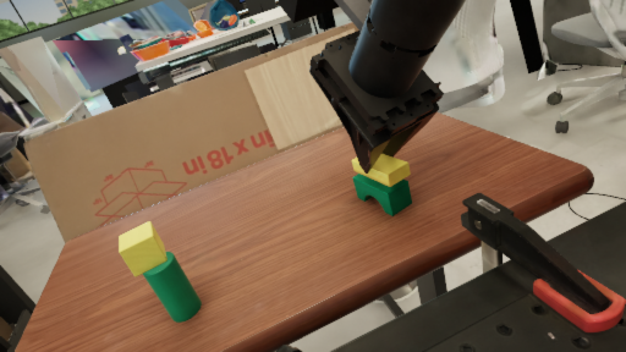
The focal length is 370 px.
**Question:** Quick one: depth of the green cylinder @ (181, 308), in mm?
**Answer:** 337

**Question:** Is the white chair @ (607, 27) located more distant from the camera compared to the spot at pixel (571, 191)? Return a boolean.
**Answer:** True

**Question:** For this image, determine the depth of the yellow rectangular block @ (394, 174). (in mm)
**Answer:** 370

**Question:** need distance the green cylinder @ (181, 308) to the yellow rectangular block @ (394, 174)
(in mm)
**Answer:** 235

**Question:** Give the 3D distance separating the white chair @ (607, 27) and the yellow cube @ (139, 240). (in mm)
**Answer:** 1842

